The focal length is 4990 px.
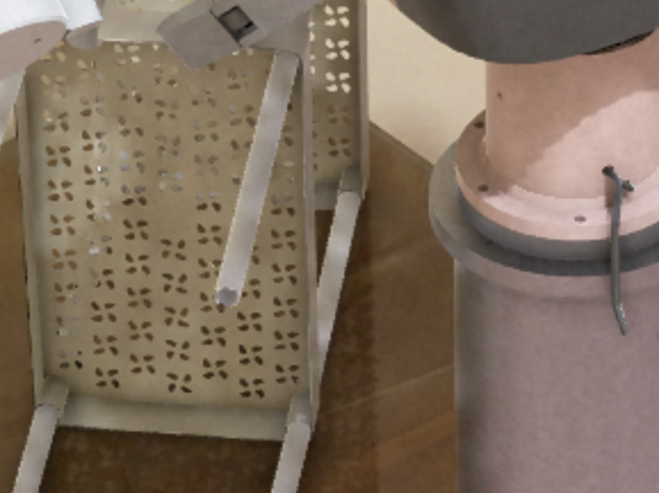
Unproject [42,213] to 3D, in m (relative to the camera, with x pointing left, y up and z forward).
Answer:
(0.193, 0.022, 3.350)

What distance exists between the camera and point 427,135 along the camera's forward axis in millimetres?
4010

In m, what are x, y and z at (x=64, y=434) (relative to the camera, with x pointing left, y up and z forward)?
(0.181, -0.129, 3.412)

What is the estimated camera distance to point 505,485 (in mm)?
2889

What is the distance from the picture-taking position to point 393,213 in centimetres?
360.8

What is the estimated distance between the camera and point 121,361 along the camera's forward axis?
3415 millimetres

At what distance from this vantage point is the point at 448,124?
158.26 inches

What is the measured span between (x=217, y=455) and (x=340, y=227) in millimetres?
246

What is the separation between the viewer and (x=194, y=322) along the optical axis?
338.7 cm

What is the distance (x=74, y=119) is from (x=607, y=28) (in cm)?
73.1

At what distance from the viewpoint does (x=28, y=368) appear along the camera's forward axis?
3472mm

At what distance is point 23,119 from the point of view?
329.4 centimetres

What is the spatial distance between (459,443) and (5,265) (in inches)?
28.48

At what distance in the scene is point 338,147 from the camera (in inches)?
142.34

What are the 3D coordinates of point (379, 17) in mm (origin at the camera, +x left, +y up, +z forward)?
(-39, 179, 3905)
